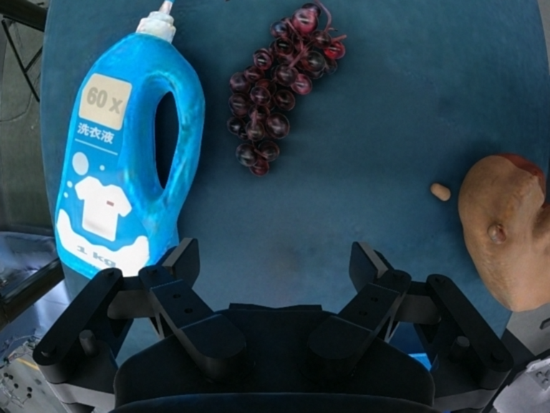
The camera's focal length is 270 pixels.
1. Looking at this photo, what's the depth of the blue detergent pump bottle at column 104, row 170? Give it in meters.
0.180 m
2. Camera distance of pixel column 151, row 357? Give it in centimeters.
5.8 cm
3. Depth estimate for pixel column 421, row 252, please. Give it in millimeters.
285 mm
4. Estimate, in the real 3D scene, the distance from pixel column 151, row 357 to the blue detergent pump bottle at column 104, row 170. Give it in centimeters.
17.2 cm
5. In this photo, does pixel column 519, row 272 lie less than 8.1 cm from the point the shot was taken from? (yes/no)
no
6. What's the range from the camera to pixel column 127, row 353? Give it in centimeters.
31.7 cm
